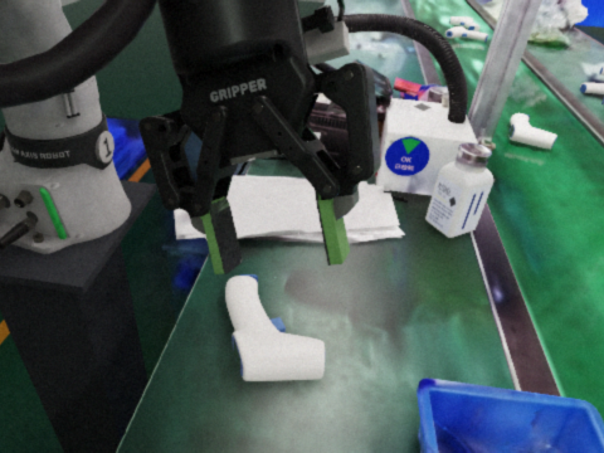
Report the depth difference of the thermometer at pixel <248, 316> with respect to point <532, 432>. Reply in plain English. The thermometer at pixel <248, 316> is farther from the camera than point <532, 432> by 0.069 m.
What is the depth value of the white bottle at pixel <452, 195>? Reply in plain English. Measured from the camera, the white bottle at pixel <452, 195> is 0.623 m away.
i need the depth for point <318, 198>
Reply in plain English. From the lens, point <318, 198> is about 0.251 m away.
whats closer to the camera point <87, 300> or point <549, 93>
Reply in plain English. Comparing point <87, 300> and point <549, 93>, the smaller distance from the camera belongs to point <87, 300>.
Please determine whether point <467, 412> is closer to the camera than point <425, 171>. True or false? true
Say the depth of point <391, 110>. Reply in plain English. The z-distance from the camera to point <391, 110> is 0.747 m.
